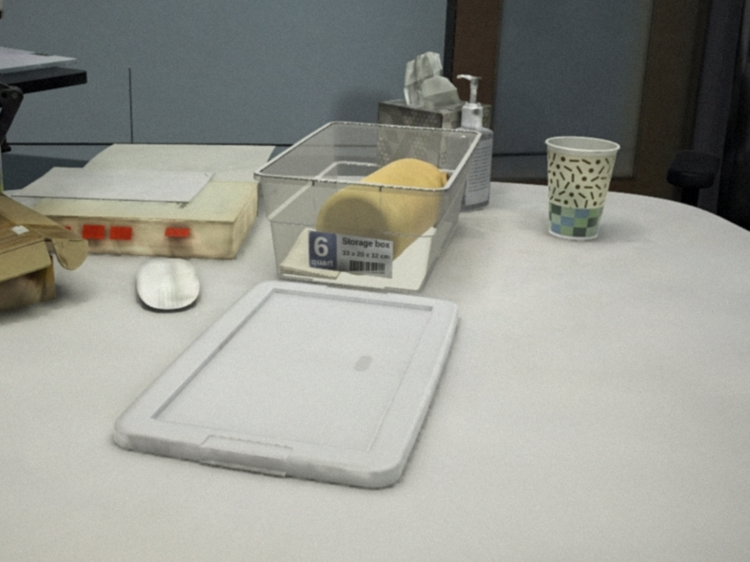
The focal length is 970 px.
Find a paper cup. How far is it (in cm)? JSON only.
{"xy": [588, 167], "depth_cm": 114.4}
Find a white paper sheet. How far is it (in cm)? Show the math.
Location: (93, 186)
Edge pixels: (33, 182), (203, 187)
Apparent size = √((203 - 33)² + (187 - 182)²) = 170 px
Actual size ≈ 21.6 cm
Distance from the camera = focal length × actual size / apparent size = 970 × 21.6 / 170 = 123.2 cm
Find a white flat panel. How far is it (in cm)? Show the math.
Location: (281, 359)
Edge pixels: (170, 364), (432, 396)
Apparent size = √((432 - 170)² + (396 - 364)²) = 264 px
Actual size ≈ 20.9 cm
Distance from the camera = focal length × actual size / apparent size = 970 × 20.9 / 264 = 76.8 cm
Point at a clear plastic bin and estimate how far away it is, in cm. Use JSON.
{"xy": [359, 231], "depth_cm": 97.3}
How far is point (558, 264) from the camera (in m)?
1.088
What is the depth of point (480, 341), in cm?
87.0
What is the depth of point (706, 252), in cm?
114.8
